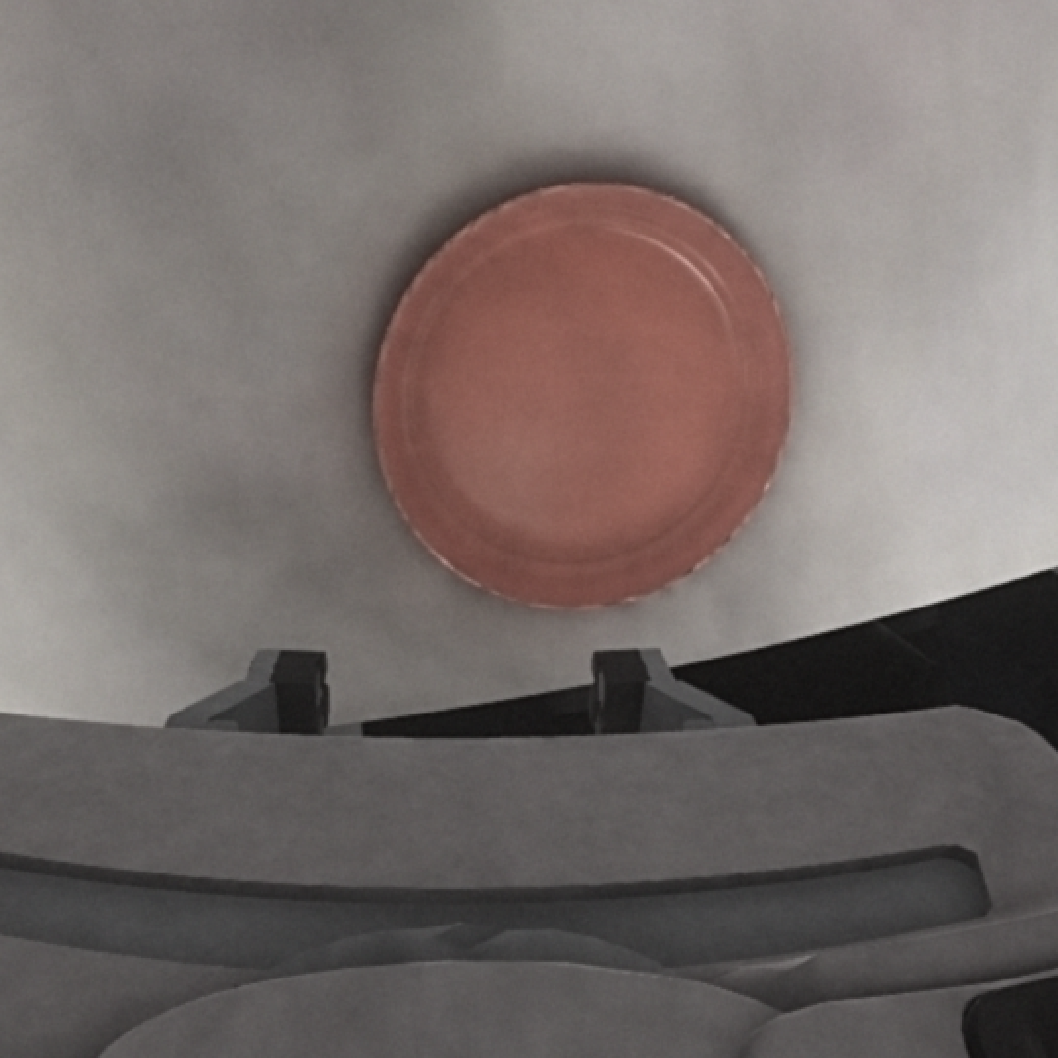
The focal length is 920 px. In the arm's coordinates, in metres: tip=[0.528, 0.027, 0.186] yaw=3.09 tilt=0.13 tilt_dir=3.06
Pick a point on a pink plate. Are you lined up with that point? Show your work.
Pink plate: pixel (519, 371)
Spot straight below the gripper: (392, 425)
Gap right in the picture ≈ 0.059 m
Gap up in the picture ≈ 0.021 m
Picture right, in the arm's axes = (cos(yaw), sin(yaw)) = (cos(3.09), sin(3.09)) = (-0.999, 0.052)
Picture up, in the arm's axes = (-sin(yaw), cos(yaw)) = (-0.052, -0.999)
Move = gap right × picture right + gap up × picture up = 0.059 × (-0.999, 0.052) + 0.021 × (-0.052, -0.999) = (-0.060, -0.018) m
Target = tip + move = (0.528, 0.027) + (-0.060, -0.018) = (0.468, 0.009) m
Length of the move = √((-0.060)² + (-0.018)²) = 0.063 m
Lined up (within 0.02 m)? 0.063 ≥ 0.02, so no
